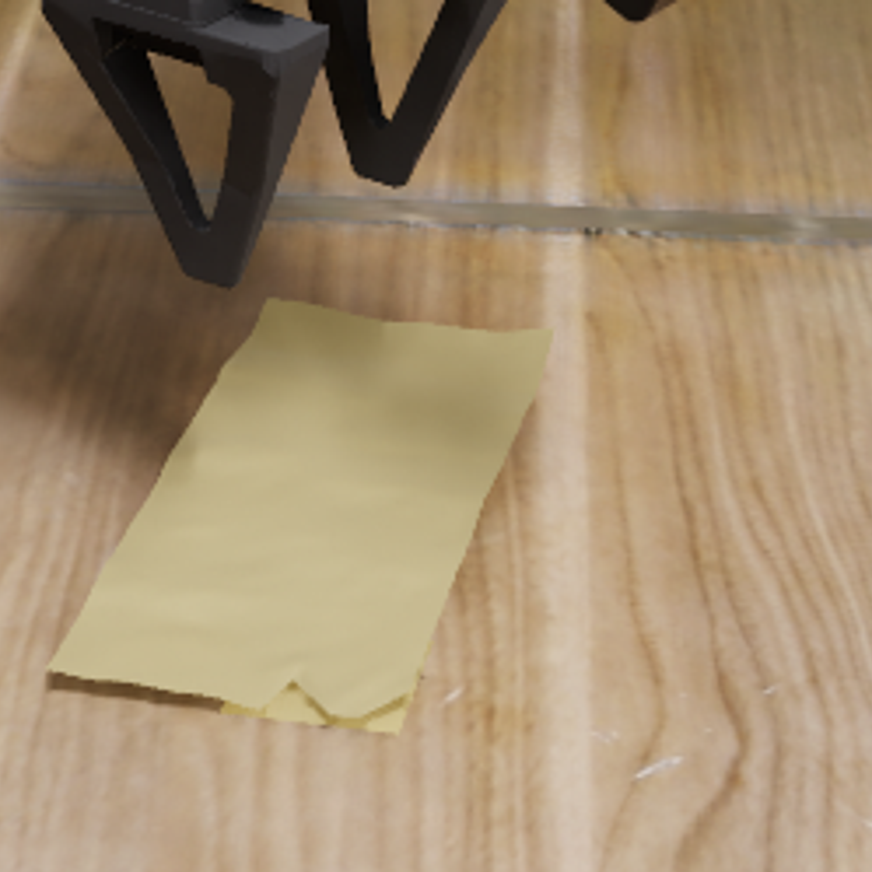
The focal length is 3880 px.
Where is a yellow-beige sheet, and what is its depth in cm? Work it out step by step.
Location: (365, 520)
Edge pixels: (333, 515), (447, 532)
Span in the image = √((447 − 333)² + (532 − 515)²) = 115 px
Physical span ≈ 2.8 cm
Distance from the camera = focal length × physical span / span in the image = 3880 × 2.8 / 115 = 94.5 cm
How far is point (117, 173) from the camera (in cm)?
113.8
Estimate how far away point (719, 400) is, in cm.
102.5
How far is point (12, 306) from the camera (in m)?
1.056
